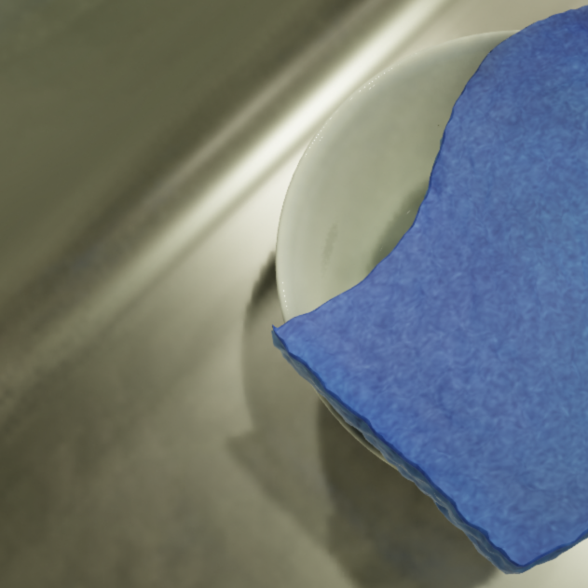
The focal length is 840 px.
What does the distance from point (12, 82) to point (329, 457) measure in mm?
124

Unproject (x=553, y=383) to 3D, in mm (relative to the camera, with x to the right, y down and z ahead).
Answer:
(49, 17, 156)

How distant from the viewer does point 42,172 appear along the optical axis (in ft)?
0.74

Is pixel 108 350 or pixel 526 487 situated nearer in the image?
pixel 526 487

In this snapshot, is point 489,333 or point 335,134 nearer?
point 489,333

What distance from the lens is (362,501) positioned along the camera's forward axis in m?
0.23

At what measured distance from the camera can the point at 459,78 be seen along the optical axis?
0.21 meters

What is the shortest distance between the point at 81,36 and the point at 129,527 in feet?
0.42

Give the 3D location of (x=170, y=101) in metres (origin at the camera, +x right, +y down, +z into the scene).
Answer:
(-0.035, -0.055, 0.243)

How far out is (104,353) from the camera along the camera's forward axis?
24.8cm

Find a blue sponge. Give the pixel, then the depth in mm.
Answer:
(551, 157), 172 mm

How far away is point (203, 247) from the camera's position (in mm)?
255

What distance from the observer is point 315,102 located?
0.866ft

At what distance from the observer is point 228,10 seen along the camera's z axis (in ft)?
0.77

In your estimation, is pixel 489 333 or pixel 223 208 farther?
pixel 223 208

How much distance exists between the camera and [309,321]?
16.9 centimetres

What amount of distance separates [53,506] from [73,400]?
0.097ft

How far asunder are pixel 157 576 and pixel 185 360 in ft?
0.19
